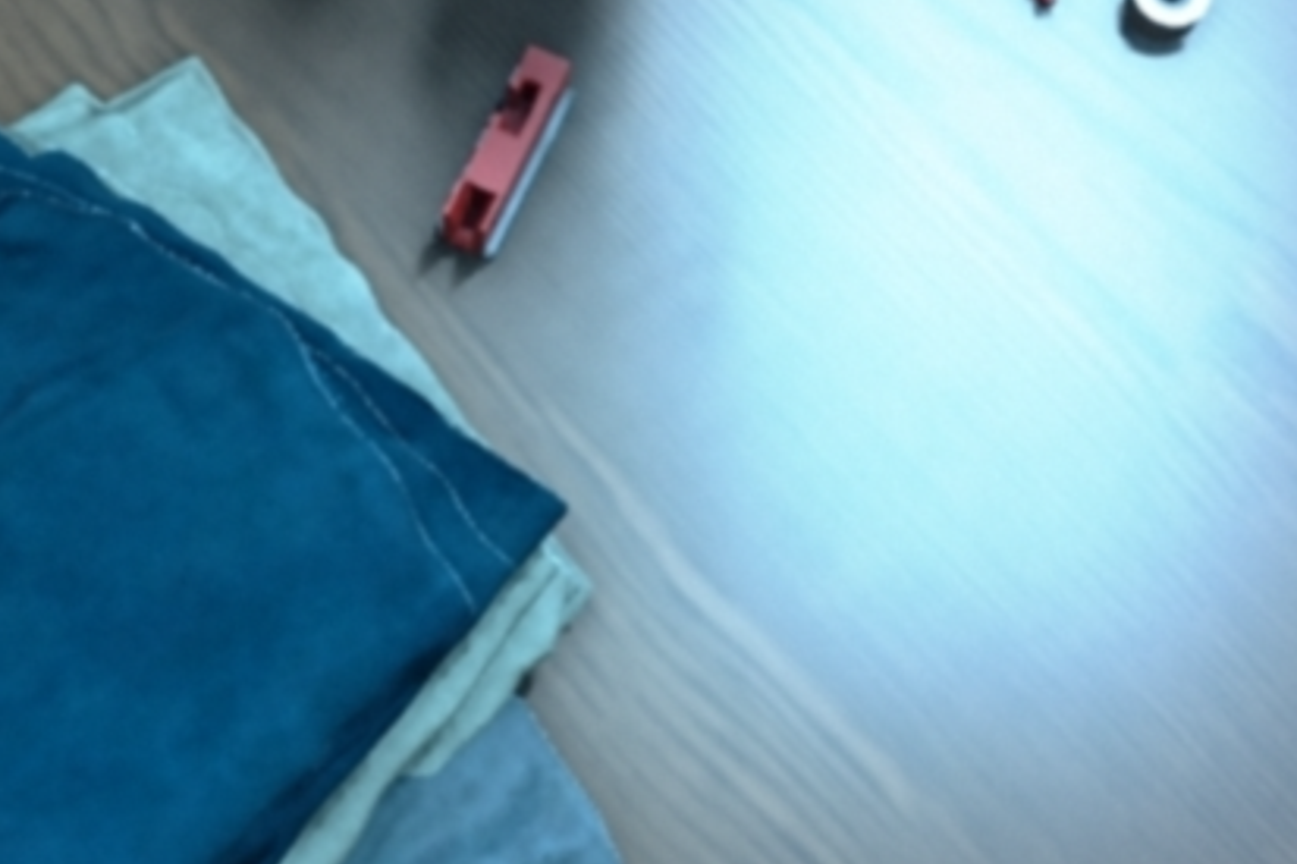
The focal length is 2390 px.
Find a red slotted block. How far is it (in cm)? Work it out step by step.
Location: (532, 111)
Edges: (460, 251), (557, 56)
Size in pixels = sqrt((557 - 460)^2 + (251 - 56)^2) = 218 px
Physical size ≈ 8.4 cm
Distance from the camera = focal length * physical size / size in pixels = 2390 * 8.4 / 218 = 92.1 cm
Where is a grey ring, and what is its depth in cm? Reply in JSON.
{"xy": [1150, 4], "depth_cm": 94.7}
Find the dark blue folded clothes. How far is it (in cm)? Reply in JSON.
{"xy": [29, 497], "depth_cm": 76.1}
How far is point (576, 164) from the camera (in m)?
0.927
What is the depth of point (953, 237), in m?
0.921
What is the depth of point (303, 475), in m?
0.798
